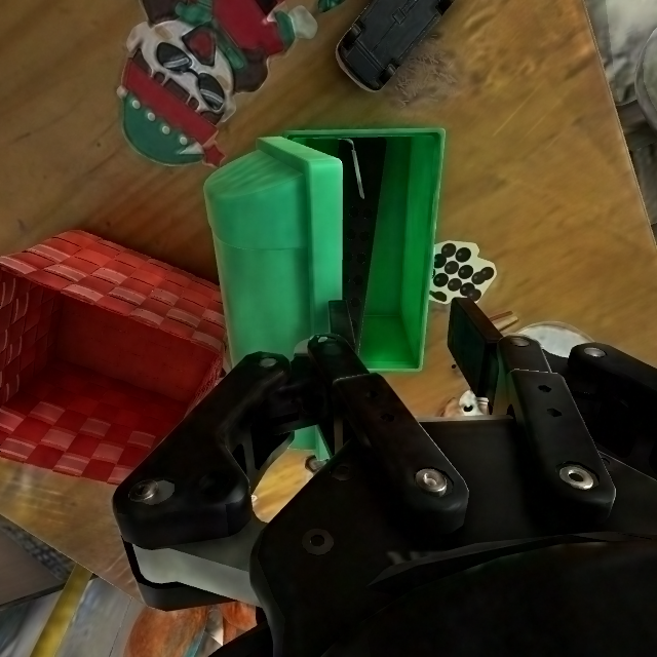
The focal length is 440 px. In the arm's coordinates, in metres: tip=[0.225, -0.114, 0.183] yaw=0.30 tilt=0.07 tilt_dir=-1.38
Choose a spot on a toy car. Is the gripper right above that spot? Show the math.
Toy car: at (370, 65)
Going straight down, the gripper lands at: (371, 240)
Error right in the image ≈ -0.004 m
Error up in the image ≈ 0.089 m
Image right, in the arm's axes = (cos(yaw), sin(yaw)) = (cos(0.30), sin(0.30)) = (0.955, 0.296)
Image up, in the arm's axes = (-sin(yaw), cos(yaw)) = (-0.296, 0.955)
Move = error right × image right + error up × image up = -0.004 × (0.955, 0.296) + 0.089 × (-0.296, 0.955) = (-0.030, 0.084) m
Goal = tip + move = (0.225, -0.114) + (-0.030, 0.084) = (0.195, -0.030) m
Distance to move = √((-0.030)² + 0.084²) = 0.089 m
Lined up (within 0.02 m)? 0.089 ≥ 0.02, so no
